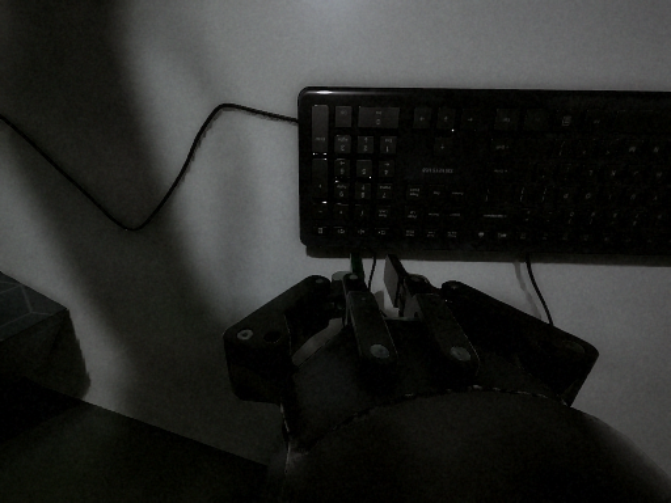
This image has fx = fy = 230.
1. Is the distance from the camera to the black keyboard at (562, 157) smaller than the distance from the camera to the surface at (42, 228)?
Yes
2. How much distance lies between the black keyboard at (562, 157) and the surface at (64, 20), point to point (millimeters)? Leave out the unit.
433
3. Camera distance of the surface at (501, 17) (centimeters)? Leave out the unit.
18.3
